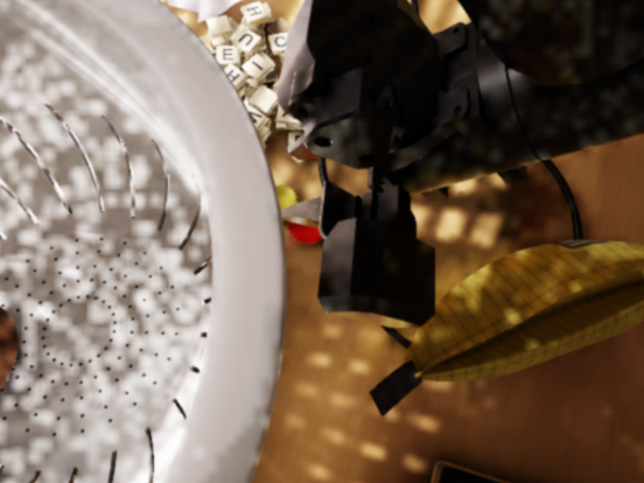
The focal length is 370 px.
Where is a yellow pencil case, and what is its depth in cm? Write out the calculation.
Position in the image: (587, 275)
Opposite edges: (516, 252), (554, 357)
Span in the image = √((554 − 516)² + (357 − 252)²) = 112 px
Actual span ≈ 7.7 cm
Distance = focal length × actual span ÷ span in the image = 370 × 7.7 ÷ 112 = 25.4 cm
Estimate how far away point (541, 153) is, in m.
0.148
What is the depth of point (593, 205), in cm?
32.2
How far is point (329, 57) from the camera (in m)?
0.124
